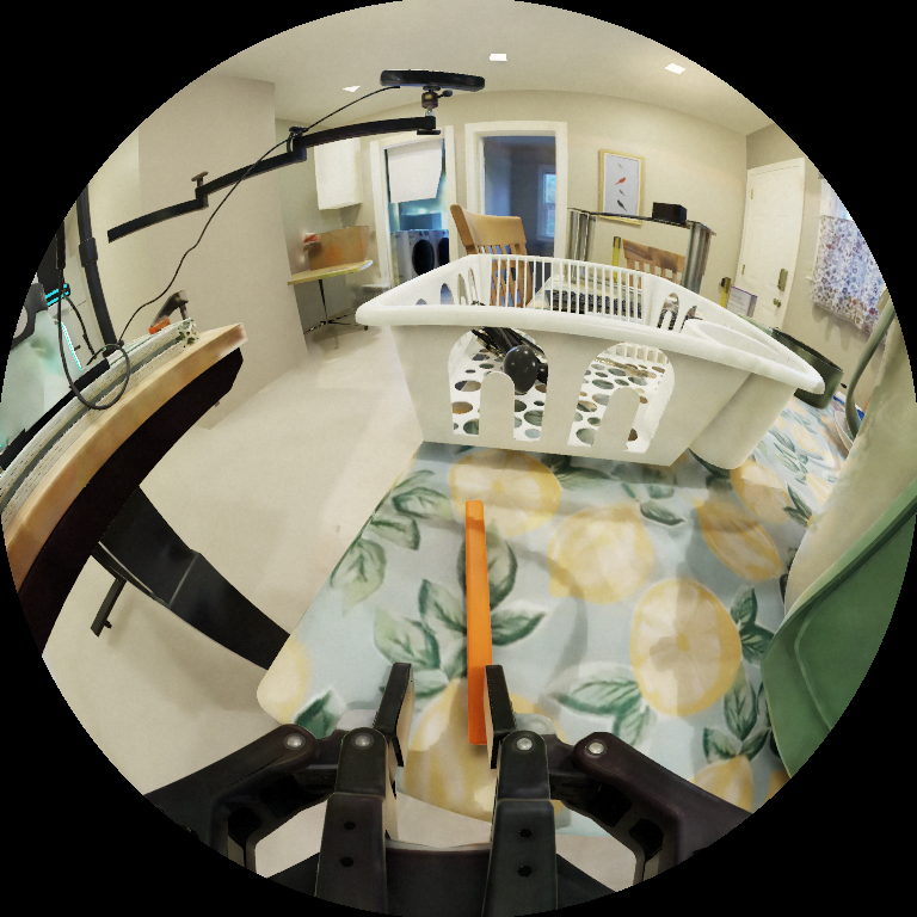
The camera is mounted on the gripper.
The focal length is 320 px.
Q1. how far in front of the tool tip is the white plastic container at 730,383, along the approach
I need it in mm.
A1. 42 mm.

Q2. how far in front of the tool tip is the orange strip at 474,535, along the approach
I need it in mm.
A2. 68 mm.

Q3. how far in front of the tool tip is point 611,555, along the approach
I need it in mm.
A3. 63 mm.

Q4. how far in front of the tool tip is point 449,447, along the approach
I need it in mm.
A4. 144 mm.

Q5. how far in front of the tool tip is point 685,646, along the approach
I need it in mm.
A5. 12 mm.

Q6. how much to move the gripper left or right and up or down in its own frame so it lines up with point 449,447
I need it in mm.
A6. Left: 3 mm, up: 94 mm.

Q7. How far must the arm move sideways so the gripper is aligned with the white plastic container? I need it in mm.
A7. Right: 173 mm.

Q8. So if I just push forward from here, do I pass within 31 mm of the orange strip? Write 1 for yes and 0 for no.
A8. 0

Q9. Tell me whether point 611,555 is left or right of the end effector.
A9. Right.

